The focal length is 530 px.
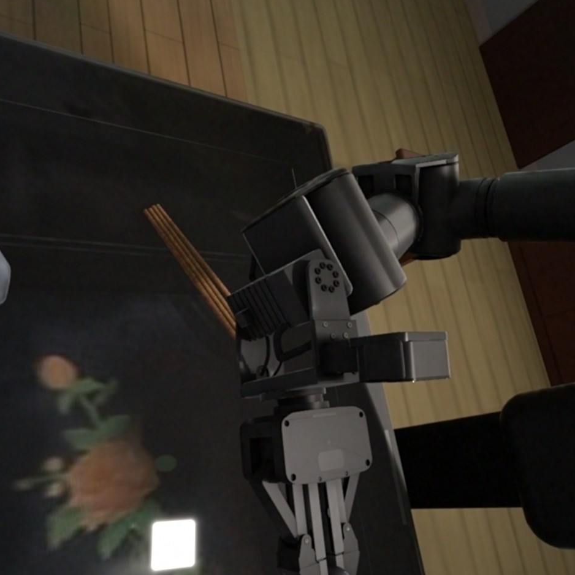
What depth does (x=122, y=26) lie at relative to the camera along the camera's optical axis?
185.2 centimetres

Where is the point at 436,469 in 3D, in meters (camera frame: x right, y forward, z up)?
(0.267, 0.940, -0.325)

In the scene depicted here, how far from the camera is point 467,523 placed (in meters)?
2.05

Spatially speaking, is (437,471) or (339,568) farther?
(437,471)

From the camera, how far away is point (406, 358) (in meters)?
0.29

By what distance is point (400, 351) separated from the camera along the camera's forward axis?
0.948 feet

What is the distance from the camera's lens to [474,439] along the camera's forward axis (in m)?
0.88

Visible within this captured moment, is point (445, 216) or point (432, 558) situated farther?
point (432, 558)

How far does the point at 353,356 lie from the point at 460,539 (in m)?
2.00

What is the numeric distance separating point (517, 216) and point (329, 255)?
31.3 cm

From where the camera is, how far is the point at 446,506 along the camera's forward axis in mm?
925

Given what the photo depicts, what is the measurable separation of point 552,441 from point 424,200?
31.3 centimetres

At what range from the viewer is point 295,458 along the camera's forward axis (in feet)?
1.13

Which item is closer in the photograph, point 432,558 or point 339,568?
point 339,568

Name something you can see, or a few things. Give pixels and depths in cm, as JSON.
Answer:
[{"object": "wooden chopstick", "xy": [218, 282], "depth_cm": 70.2}]

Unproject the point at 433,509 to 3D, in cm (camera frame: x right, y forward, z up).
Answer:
(54.4, 196.5, -83.1)

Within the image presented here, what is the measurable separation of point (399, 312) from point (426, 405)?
0.39m

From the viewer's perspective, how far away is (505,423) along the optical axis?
642 mm
